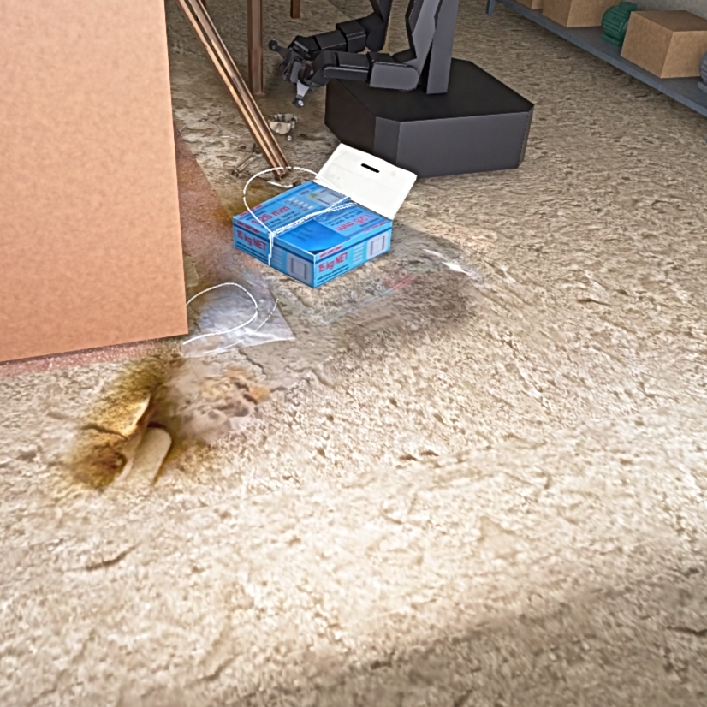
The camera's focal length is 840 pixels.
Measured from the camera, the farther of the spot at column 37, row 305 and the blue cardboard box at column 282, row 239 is the blue cardboard box at column 282, row 239.
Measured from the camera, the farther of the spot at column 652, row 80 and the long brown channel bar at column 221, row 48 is the spot at column 652, row 80.
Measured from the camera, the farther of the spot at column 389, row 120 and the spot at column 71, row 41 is the spot at column 389, row 120.
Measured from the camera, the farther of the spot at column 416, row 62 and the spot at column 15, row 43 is the spot at column 416, row 62.
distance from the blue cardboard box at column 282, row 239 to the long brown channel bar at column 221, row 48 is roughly 0.71 m
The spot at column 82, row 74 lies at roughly 1.65 m from the camera.
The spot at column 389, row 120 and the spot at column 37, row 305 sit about 1.35 m from each other.
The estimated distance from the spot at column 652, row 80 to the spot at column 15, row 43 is 2.95 m.
